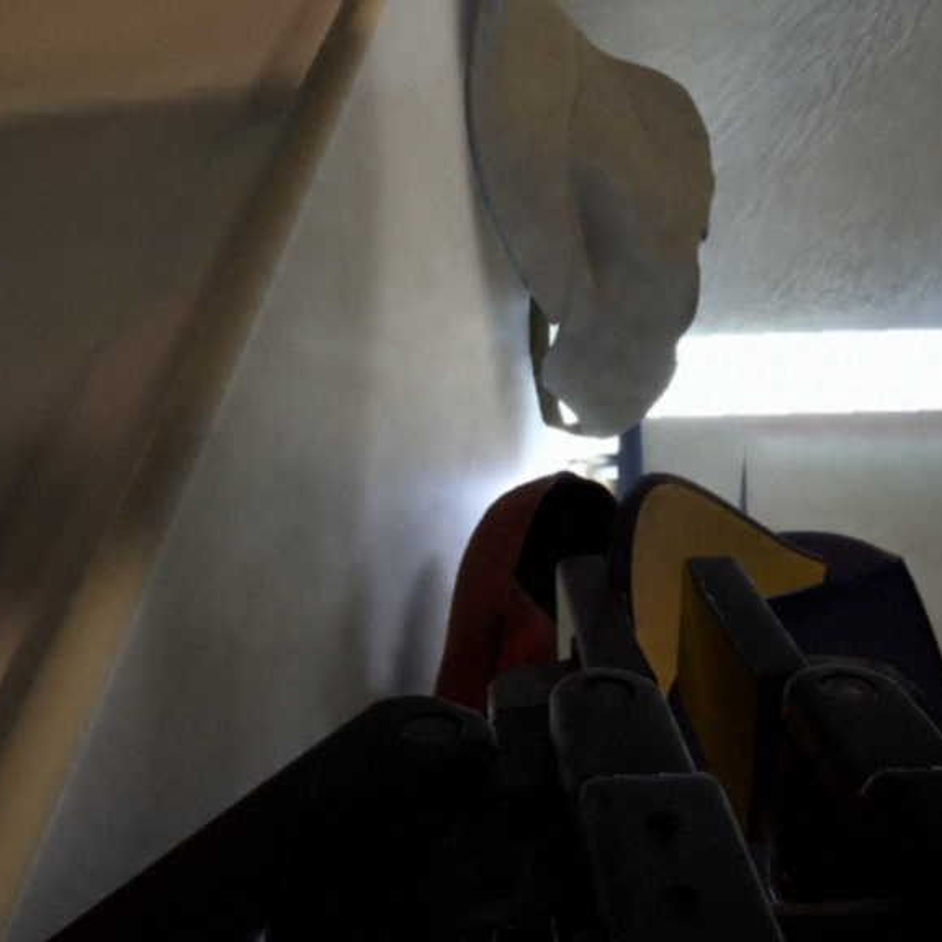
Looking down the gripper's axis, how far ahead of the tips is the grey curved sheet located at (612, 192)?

about 339 millimeters

